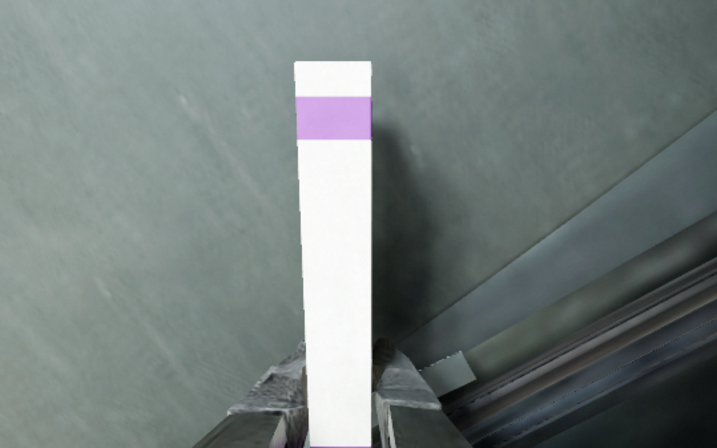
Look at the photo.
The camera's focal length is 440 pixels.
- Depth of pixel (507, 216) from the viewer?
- About 6.1 in
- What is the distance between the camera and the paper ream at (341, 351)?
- About 3.7 in
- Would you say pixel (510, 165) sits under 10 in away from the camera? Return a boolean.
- True
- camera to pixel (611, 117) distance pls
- About 5.7 in
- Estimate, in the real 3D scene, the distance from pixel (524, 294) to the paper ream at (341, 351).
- About 3.7 in
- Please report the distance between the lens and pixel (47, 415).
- About 7.1 in
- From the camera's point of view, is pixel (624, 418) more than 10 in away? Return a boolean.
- False
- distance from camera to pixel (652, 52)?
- About 5.5 in
